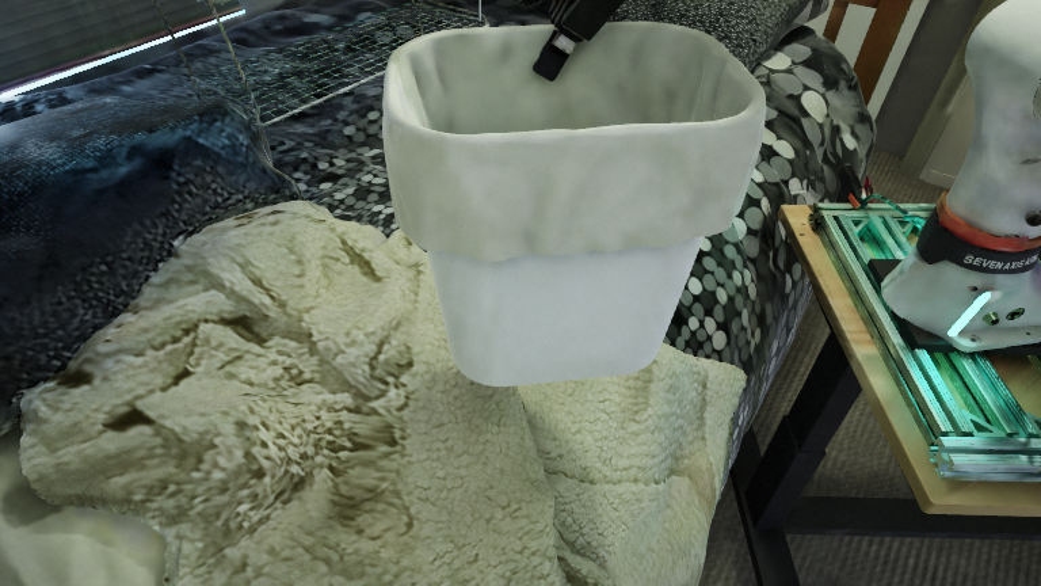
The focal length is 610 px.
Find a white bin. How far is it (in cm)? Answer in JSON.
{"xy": [553, 289], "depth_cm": 48.6}
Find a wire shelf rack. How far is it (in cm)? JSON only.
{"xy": [197, 77], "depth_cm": 111.1}
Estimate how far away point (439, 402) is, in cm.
66.4
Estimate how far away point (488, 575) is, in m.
0.574
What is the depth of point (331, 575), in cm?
58.4
